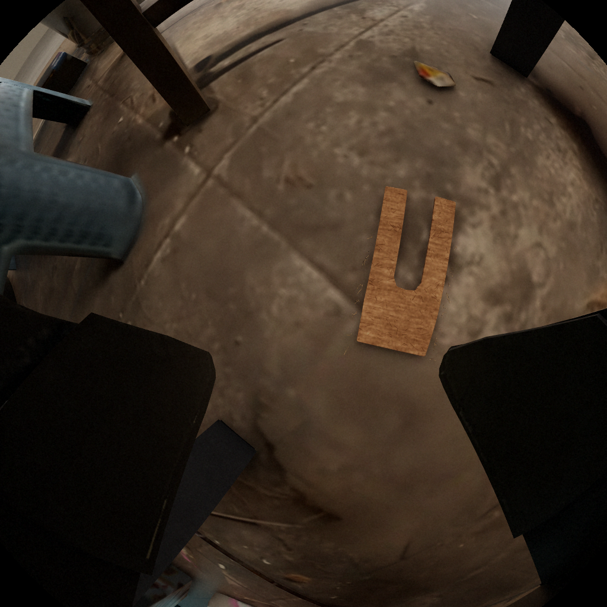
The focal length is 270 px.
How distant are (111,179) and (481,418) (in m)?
0.305

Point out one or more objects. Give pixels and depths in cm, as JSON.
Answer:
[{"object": "small yellow scrap", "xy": [435, 75], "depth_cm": 13.8}]

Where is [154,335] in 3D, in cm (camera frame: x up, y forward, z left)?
(-0.6, 4.8, 3.0)

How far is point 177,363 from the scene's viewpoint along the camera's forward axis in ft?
0.189

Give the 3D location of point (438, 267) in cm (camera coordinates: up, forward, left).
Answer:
(2.3, 15.4, -8.7)

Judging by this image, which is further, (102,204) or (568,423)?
(102,204)

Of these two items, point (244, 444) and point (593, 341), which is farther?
point (244, 444)

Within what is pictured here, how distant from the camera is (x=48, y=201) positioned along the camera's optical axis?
0.125m

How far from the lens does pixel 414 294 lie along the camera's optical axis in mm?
160

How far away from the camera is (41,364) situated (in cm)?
2.0

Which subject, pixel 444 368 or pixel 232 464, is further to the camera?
pixel 232 464

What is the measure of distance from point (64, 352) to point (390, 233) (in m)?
0.170

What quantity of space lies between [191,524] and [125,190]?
10.66 inches

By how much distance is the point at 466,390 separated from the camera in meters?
0.065

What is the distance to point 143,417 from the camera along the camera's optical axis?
0.136 feet

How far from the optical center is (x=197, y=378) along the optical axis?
6.9 cm

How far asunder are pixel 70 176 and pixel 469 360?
10.99 inches

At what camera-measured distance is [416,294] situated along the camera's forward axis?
0.522ft
